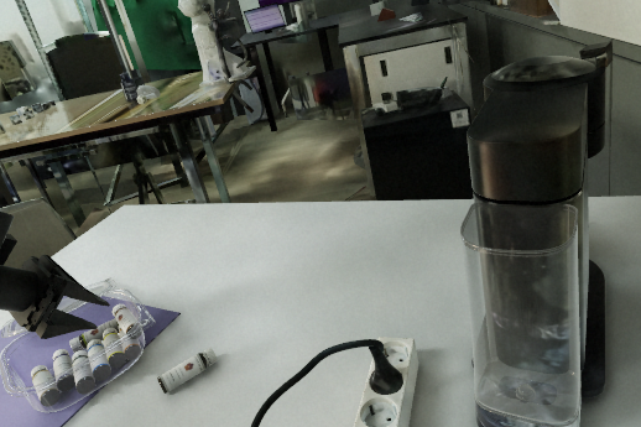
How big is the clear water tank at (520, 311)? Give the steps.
Physical span ≈ 20.1 cm
Endpoints: (518, 206), (523, 420)
Apparent span = √((523 - 518)² + (420 - 206)²) = 214 px
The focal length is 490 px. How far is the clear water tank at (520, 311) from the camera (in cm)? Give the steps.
Depth = focal length · physical span / apparent span = 490 · 20.1 / 214 = 46.0 cm
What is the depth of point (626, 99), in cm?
158.2
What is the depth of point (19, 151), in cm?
204.0
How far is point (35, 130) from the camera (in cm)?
214.8
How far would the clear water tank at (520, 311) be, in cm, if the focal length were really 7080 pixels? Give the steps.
Depth = focal length · physical span / apparent span = 7080 · 20.1 / 214 = 665.0 cm
